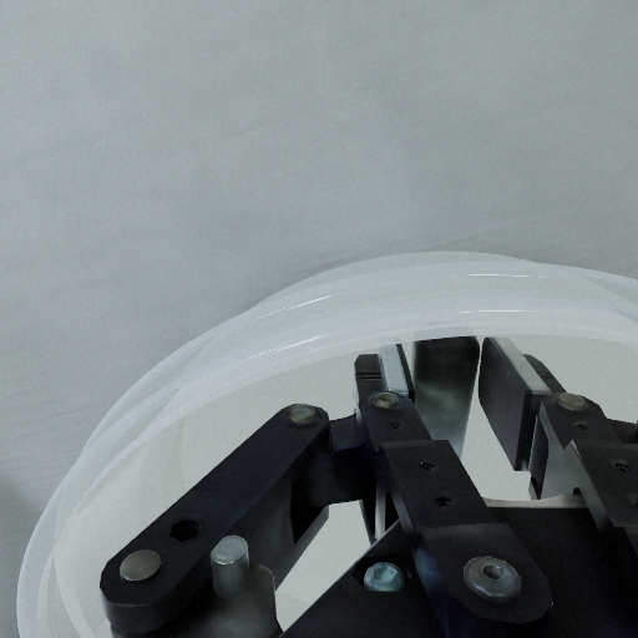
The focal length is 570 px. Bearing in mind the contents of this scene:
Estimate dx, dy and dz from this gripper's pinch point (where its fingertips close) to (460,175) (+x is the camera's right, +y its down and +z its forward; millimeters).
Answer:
(8, -60, 9)

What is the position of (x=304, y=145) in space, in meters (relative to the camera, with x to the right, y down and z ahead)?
(-0.004, -0.054, 0.177)

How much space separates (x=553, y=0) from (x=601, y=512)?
0.136 m

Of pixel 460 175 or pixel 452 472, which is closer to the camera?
pixel 452 472

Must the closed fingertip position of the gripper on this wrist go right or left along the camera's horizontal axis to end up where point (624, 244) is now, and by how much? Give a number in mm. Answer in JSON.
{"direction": "right", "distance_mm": 65}

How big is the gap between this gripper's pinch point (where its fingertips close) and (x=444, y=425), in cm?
2.3

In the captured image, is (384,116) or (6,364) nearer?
(384,116)

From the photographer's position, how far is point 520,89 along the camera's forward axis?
6.57 inches

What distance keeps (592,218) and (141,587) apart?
0.562ft

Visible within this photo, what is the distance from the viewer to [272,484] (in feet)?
0.328

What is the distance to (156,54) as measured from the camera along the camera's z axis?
0.541ft

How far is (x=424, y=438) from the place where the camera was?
11.2cm

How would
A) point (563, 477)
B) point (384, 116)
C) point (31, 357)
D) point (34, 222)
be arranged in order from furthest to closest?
point (31, 357), point (34, 222), point (384, 116), point (563, 477)

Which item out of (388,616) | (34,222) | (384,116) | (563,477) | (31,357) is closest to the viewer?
(388,616)

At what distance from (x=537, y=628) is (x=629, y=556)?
0.066 feet

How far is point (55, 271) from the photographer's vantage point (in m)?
0.202

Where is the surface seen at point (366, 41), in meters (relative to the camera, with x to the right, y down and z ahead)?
(0.014, -0.078, 0.162)

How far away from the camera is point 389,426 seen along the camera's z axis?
0.116 metres

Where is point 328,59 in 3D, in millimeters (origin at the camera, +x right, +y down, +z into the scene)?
(3, -74, 164)

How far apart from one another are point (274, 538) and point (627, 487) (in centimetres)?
6.1

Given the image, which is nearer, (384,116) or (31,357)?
(384,116)

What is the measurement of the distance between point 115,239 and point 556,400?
0.481 ft

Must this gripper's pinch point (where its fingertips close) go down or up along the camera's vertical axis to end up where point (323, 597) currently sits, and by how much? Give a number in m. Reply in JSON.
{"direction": "down", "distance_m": 0.024}

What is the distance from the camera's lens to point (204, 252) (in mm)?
196

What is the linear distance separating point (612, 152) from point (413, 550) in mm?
147

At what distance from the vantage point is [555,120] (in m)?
0.171

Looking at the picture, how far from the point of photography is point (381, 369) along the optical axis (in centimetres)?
15.0
